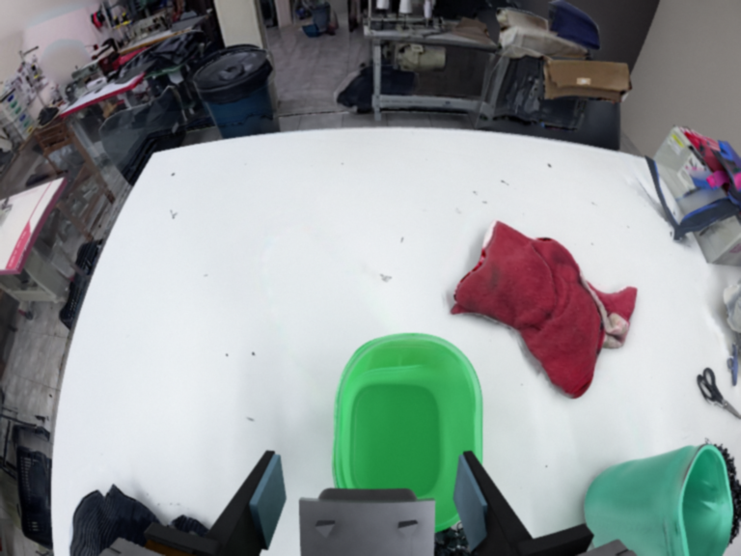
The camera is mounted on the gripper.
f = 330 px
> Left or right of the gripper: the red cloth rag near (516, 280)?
Right
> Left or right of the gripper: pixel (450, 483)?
Right
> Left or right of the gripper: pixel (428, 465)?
Right
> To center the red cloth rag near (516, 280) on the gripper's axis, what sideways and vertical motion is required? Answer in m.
0.22 m to the right, 0.08 m up
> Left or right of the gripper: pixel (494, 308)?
Right
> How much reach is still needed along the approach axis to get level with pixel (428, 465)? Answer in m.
0.23 m
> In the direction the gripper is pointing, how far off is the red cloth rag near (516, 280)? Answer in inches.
13 in
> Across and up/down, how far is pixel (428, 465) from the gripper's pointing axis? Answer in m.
0.08 m to the right, 0.16 m down
